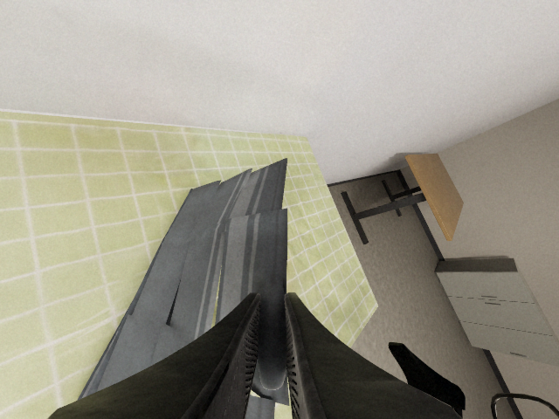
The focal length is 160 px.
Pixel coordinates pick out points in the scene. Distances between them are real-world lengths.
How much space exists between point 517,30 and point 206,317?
3.076 ft

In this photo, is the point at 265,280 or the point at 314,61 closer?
the point at 265,280

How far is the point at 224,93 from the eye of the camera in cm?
29.8

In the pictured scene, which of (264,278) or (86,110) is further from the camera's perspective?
(86,110)

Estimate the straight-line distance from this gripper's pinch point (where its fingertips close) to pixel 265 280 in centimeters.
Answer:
1.5

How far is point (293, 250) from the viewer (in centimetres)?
38.1

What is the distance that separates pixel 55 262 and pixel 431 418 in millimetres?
331

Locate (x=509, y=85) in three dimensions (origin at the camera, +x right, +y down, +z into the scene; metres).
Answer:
(1.190, -0.639, 0.840)

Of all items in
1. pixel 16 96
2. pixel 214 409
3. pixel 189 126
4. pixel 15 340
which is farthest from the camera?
pixel 189 126

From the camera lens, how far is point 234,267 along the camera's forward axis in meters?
0.124

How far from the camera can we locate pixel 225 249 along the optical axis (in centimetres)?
13.6

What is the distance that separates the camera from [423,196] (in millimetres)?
1379

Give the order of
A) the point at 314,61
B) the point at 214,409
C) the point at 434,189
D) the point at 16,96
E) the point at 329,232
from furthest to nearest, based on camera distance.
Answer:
the point at 434,189
the point at 329,232
the point at 314,61
the point at 16,96
the point at 214,409

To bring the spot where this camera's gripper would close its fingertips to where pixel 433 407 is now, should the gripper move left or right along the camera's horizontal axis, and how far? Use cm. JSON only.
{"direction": "right", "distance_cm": 2.6}

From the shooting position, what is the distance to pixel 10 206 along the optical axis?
18.5 centimetres

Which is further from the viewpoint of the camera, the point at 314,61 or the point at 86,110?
the point at 314,61

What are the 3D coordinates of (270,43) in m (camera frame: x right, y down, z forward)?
(-0.014, -0.252, 0.246)

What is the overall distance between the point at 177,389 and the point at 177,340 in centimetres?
14.8

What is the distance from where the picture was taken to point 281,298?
0.255ft

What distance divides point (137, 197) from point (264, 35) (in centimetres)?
30.5

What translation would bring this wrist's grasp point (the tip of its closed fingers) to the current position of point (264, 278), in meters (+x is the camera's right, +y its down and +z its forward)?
(-0.005, -0.014, 0.006)

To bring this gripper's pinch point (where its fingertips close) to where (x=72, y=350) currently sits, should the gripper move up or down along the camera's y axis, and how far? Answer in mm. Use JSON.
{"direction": "down", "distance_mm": 102}

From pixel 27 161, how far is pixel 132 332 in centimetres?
25.0

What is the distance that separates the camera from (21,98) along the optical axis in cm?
20.3

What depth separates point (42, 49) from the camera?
0.172 metres

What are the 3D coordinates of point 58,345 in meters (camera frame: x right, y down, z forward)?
(-0.237, 0.146, 0.175)

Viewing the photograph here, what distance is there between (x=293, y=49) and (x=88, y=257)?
0.421 m
